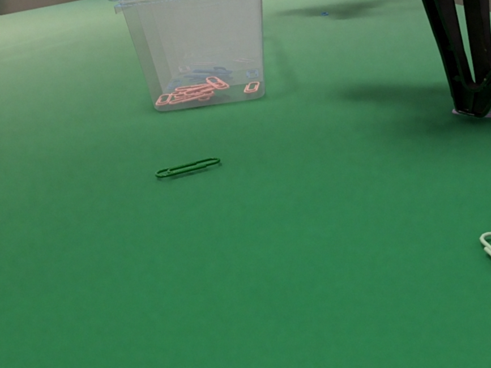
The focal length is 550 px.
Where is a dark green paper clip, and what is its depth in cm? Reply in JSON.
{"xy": [176, 167], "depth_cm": 23.3}
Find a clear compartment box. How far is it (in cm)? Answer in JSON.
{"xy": [192, 44], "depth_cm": 31.7}
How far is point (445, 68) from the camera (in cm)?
24.3
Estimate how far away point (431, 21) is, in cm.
23.3
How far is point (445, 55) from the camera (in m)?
0.241
